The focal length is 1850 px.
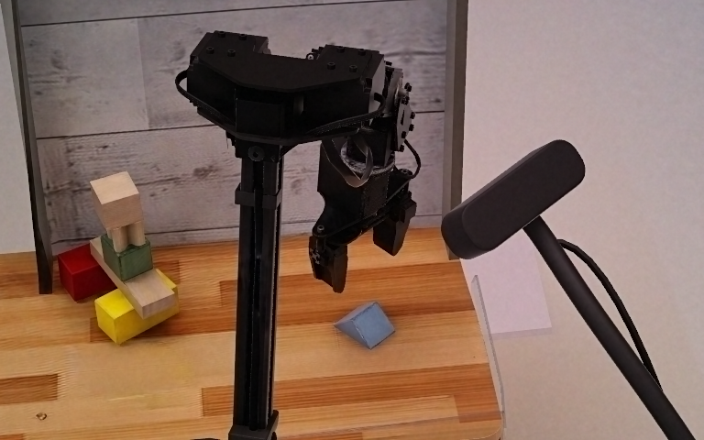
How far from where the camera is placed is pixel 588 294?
3.197ft

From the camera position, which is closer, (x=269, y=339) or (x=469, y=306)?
(x=269, y=339)

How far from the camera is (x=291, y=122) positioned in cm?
99.2

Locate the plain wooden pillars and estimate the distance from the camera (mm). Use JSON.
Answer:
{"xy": [137, 233], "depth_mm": 1403}

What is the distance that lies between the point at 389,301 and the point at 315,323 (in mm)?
63

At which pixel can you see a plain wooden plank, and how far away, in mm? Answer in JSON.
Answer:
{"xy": [151, 291], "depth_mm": 1417}

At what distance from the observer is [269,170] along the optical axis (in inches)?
39.16

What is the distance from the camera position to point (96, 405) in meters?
1.39

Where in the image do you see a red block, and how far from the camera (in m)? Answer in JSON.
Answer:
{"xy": [78, 284], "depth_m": 1.461}

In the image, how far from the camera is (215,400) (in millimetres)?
1388

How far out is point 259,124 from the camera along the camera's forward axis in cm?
98.2

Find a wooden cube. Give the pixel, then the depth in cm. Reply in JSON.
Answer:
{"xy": [121, 205], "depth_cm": 137.8}

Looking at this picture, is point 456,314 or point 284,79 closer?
point 284,79

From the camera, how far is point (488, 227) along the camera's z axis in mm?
966

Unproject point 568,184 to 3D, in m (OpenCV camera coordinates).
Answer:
(0.117, -0.019, 0.996)

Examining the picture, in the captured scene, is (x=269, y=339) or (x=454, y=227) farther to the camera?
(x=269, y=339)

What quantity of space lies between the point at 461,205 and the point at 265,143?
11.0 centimetres

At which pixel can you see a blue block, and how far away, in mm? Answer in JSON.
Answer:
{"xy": [364, 330], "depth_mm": 1427}

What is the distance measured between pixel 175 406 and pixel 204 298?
12.1cm

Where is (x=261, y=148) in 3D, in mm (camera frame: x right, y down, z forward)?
(-48, -38, 988)

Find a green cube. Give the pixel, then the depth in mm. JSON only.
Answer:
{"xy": [138, 258], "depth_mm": 1419}

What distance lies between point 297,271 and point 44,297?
20.4cm

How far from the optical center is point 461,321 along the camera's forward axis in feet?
4.76
